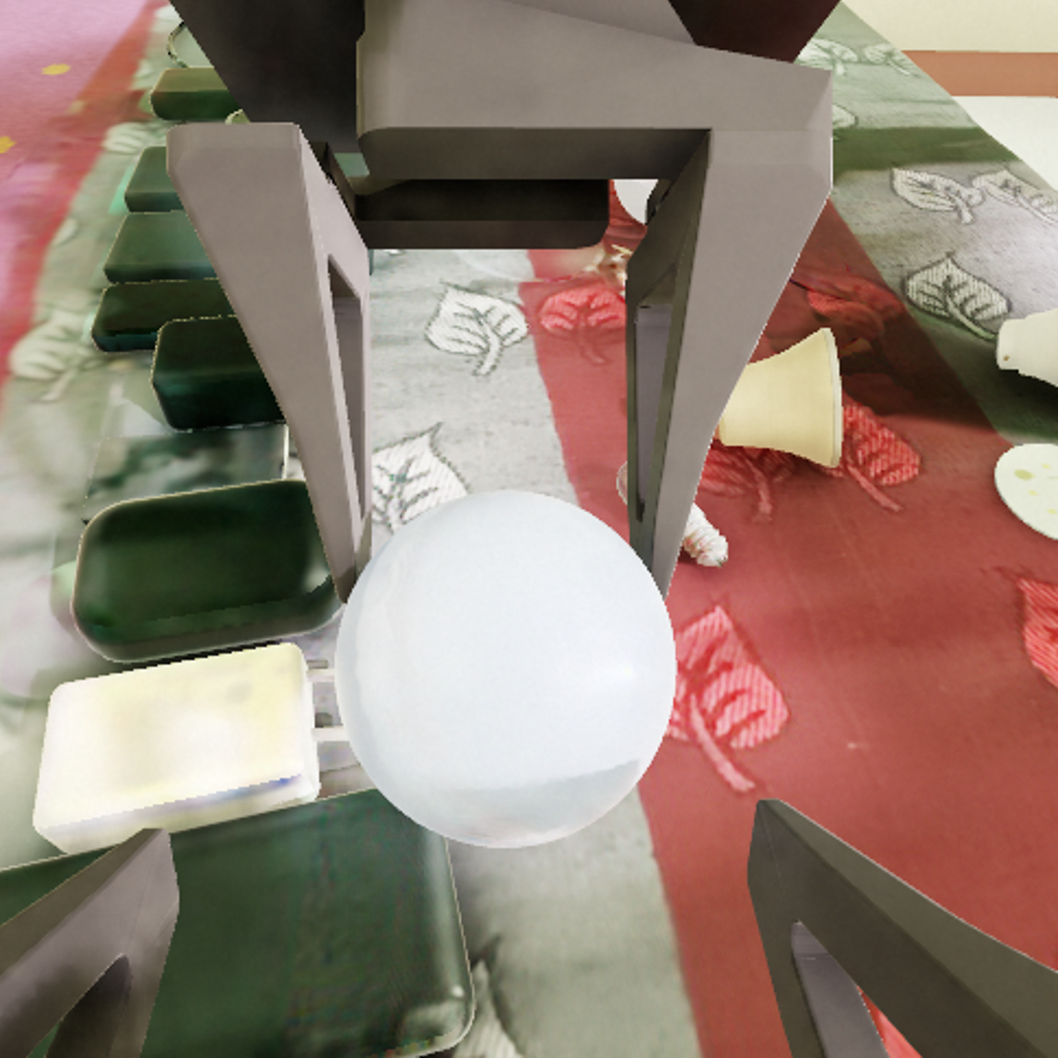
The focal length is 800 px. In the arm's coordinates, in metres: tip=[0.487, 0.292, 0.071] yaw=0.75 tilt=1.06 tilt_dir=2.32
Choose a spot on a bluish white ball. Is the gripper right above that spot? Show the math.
Bluish white ball: at (506, 704)
Spot straight below the gripper: (472, 995)
Error right in the image ≈ 0.006 m
Error up in the image ≈ 0.018 m
Image right, in the arm's axes = (cos(yaw), sin(yaw)) = (cos(0.75), sin(0.75)) = (0.732, 0.682)
Image up, in the arm's axes = (-sin(yaw), cos(yaw)) = (-0.682, 0.732)
Move = error right × image right + error up × image up = 0.006 × (0.732, 0.682) + 0.018 × (-0.682, 0.732) = (-0.008, 0.017) m
Target = tip + move = (0.487, 0.292) + (-0.008, 0.017) = (0.479, 0.309) m
Distance to move = √((-0.008)² + 0.017²) = 0.019 m
Lined up (within 0.02 m)? 0.019 < 0.02, so yes
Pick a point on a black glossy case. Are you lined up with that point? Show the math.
Black glossy case: at (243, 558)
Spot straight below the gripper: (472, 995)
Error right in the image ≈ -0.075 m
Error up in the image ≈ 0.123 m
Image right, in the arm's axes = (cos(yaw), sin(yaw)) = (cos(0.75), sin(0.75)) = (0.732, 0.682)
Image up, in the arm's axes = (-sin(yaw), cos(yaw)) = (-0.682, 0.732)
Move = error right × image right + error up × image up = -0.075 × (0.732, 0.682) + 0.123 × (-0.682, 0.732) = (-0.139, 0.039) m
Target = tip + move = (0.487, 0.292) + (-0.139, 0.039) = (0.348, 0.331) m
Distance to move = √((-0.139)² + 0.039²) = 0.144 m
Lined up (within 0.02 m)? 0.144 ≥ 0.02, so no
